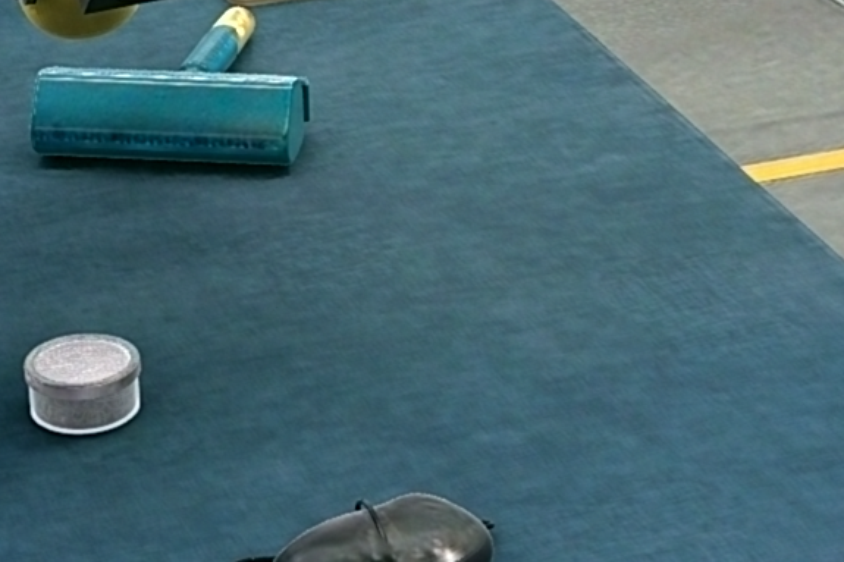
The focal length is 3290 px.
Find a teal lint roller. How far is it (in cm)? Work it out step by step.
Position in the image: (210, 97)
Edges: (36, 77), (309, 88)
Size in pixels = √((309 − 36)² + (88 − 77)²) = 273 px
Actual size ≈ 17.4 cm
Depth = focal length × actual size / size in pixels = 3290 × 17.4 / 273 = 209.7 cm
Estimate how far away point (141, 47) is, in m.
2.274
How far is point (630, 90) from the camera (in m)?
2.178
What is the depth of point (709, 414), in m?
1.766
